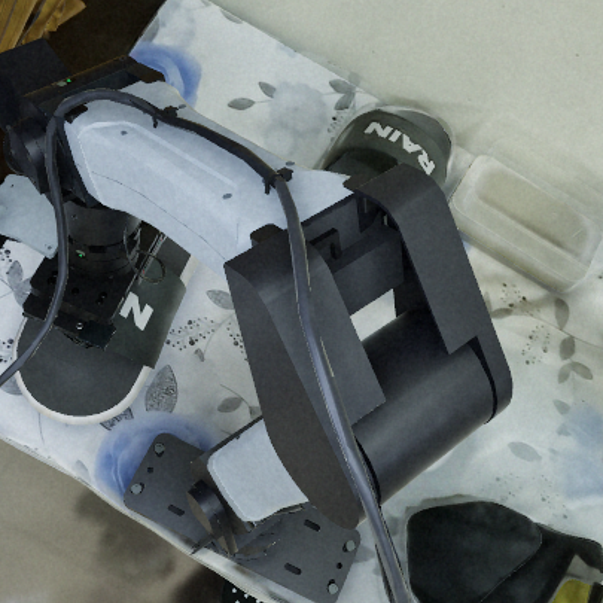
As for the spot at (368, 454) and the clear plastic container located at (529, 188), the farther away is the clear plastic container located at (529, 188).
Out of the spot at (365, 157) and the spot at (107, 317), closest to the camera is the spot at (107, 317).
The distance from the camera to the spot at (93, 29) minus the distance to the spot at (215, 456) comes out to 34.5 centimeters.
